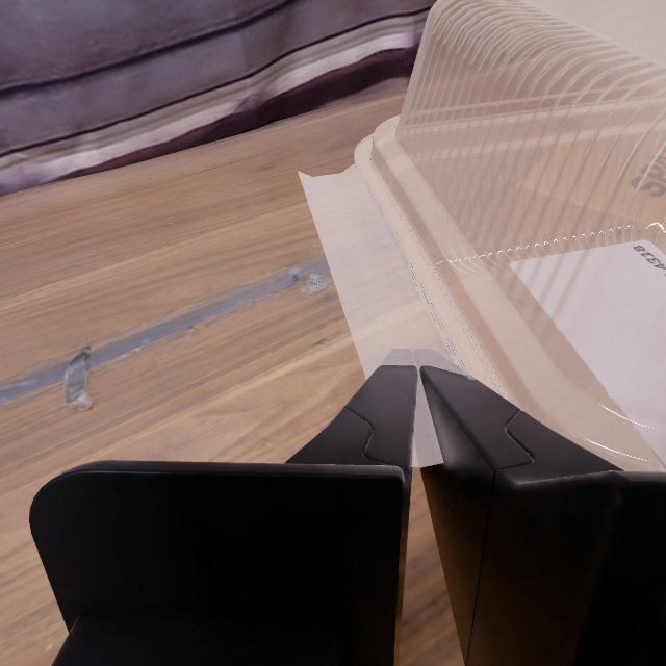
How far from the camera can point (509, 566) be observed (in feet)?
0.183

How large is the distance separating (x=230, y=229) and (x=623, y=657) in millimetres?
425

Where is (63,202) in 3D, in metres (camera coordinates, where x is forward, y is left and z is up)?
(0.481, 0.256, 0.124)

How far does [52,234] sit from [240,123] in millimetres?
241

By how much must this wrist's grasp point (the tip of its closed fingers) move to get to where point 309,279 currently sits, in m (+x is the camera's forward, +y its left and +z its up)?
(0.270, 0.034, 0.049)

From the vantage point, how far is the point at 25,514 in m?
0.255

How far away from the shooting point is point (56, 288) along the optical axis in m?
0.386

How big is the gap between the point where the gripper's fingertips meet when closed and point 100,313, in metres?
0.313

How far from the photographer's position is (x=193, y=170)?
517 millimetres

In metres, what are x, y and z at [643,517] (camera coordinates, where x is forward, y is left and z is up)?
(0.035, -0.022, -0.013)

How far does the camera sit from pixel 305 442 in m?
0.278

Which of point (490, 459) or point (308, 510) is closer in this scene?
point (308, 510)

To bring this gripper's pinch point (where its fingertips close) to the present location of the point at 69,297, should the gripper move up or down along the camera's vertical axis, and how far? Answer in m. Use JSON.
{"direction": "up", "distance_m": 0.035}

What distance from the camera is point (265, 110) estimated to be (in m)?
0.578

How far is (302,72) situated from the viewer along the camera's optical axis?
1.918 feet

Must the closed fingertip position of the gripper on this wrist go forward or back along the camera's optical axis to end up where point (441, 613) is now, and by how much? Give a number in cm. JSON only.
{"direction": "forward", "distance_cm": 10.4}

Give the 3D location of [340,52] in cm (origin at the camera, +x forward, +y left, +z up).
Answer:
(59.5, -0.9, 33.0)

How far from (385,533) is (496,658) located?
37mm

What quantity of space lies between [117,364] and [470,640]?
30.1 cm

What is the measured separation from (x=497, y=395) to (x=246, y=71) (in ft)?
1.789

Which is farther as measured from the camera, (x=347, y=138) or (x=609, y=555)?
(x=347, y=138)

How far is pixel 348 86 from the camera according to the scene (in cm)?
62.6

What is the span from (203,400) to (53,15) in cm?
36.0

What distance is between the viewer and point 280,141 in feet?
1.829

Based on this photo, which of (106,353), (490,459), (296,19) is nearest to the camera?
(490,459)

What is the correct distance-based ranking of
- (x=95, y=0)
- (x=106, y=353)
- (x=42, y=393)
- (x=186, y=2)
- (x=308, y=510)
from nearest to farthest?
(x=308, y=510), (x=42, y=393), (x=106, y=353), (x=95, y=0), (x=186, y=2)

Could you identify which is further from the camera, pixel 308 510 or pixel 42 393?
pixel 42 393
